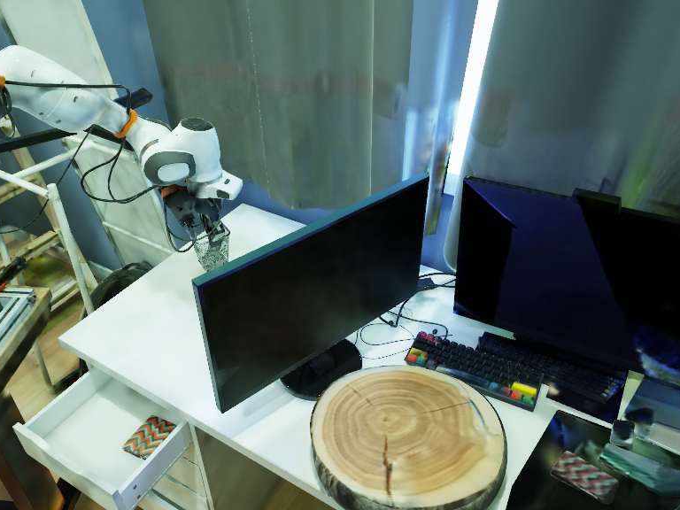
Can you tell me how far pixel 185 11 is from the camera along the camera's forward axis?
138.5 centimetres

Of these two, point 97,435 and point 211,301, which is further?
point 97,435

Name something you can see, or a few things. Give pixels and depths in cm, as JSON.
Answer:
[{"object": "mesh basket", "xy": [220, 257], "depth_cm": 154.3}, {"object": "black monitor", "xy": [508, 274], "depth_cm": 127.1}, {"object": "desk drawer", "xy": [72, 428], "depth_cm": 131.5}, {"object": "teal rectangular slab", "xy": [618, 456], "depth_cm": 111.0}]

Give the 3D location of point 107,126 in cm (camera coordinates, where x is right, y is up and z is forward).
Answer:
(-50.8, 28.1, 118.4)

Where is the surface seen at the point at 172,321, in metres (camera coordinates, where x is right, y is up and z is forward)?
(-0.434, -0.173, 1.409)

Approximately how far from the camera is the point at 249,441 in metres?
1.13

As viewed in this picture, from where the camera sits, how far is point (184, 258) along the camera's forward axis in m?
1.62

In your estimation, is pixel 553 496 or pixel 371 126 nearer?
pixel 553 496

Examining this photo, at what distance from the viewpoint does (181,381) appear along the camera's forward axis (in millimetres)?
1255

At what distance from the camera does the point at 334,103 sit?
1407 mm

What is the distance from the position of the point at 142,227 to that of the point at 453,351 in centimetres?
117.1

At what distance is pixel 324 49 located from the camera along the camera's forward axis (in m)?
1.33

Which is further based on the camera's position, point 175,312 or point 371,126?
point 175,312

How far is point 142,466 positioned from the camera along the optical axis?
1.16 m

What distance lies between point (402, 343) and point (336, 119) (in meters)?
0.60

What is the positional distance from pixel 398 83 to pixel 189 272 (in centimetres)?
79.1

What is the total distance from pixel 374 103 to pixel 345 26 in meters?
0.20

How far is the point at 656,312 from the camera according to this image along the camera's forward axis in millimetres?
1165
